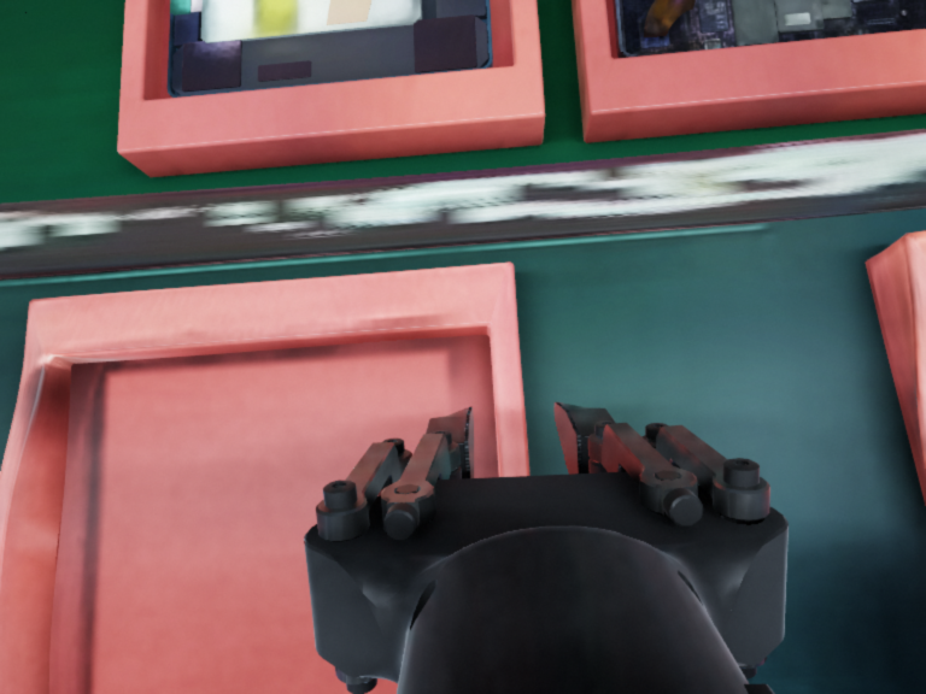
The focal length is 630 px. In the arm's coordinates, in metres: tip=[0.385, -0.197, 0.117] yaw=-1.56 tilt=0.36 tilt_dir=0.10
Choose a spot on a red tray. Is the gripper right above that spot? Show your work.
Red tray: pixel (744, 83)
Going straight down, the gripper lands at: (514, 417)
Error right in the picture ≈ 0.116 m
Error up in the picture ≈ 0.146 m
Picture right, in the arm's axes = (cos(yaw), sin(yaw)) = (cos(-1.56), sin(-1.56)) = (0.011, -1.000)
Picture up, in the arm's axes = (-sin(yaw), cos(yaw)) = (1.000, 0.011)
Move = error right × picture right + error up × picture up = 0.116 × (0.011, -1.000) + 0.146 × (1.000, 0.011) = (0.147, -0.114) m
New position = tip + move = (0.385, -0.197) + (0.147, -0.114) = (0.532, -0.311) m
Distance to move = √(0.147² + (-0.114)²) = 0.186 m
Lined up (within 0.02 m)? 0.186 ≥ 0.02, so no
